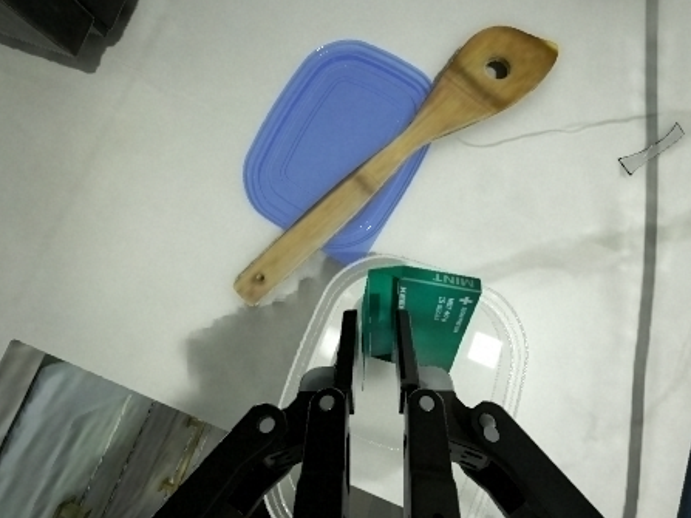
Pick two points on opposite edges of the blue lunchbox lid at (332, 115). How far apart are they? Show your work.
True span ≈ 16.2 cm
Endpoints: (249, 200), (393, 55)
Apparent span = sqrt((393 - 249)^2 + (200 - 55)^2) = 204 px
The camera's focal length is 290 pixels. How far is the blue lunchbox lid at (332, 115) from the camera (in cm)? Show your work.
Distance = focal length * true span / apparent span = 290 * 16.2 / 204 = 23.0 cm
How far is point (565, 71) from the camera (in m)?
0.238
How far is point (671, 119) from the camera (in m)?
0.234
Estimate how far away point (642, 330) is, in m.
0.219
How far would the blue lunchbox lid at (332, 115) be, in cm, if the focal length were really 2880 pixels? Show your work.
Distance = focal length * true span / apparent span = 2880 * 16.2 / 204 = 228.7 cm
